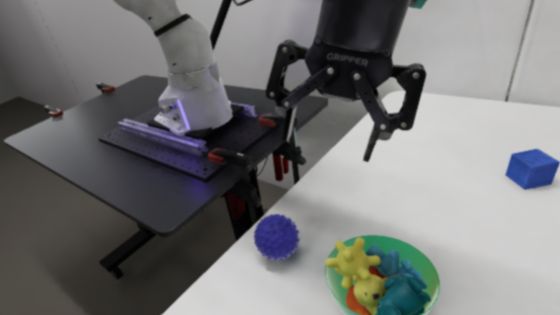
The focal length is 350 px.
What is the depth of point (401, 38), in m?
1.06
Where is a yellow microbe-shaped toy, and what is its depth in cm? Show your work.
Pixel: (346, 261)
Opposite edges: (334, 243), (367, 280)
Size in pixels = √((367 - 334)² + (280 - 243)²) = 50 px
True size ≈ 7.5 cm
Distance from the camera = focal length × true size / size in pixels = 350 × 7.5 / 50 = 52.5 cm
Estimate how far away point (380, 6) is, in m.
0.28
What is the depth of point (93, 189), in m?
0.79
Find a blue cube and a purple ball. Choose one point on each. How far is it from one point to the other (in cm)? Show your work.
Blue cube: at (537, 175), depth ≈ 66.8 cm
Purple ball: at (280, 244), depth ≈ 60.6 cm
Gap in the image plane ≈ 52.1 cm
Depth gap = 66.8 - 60.6 = 6.2 cm
Straight-line distance = √(gap in the image plane² + depth gap²) = √(52.1² + 6.2²) = 52.5 cm
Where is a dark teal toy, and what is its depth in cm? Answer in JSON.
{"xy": [391, 304], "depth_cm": 45.2}
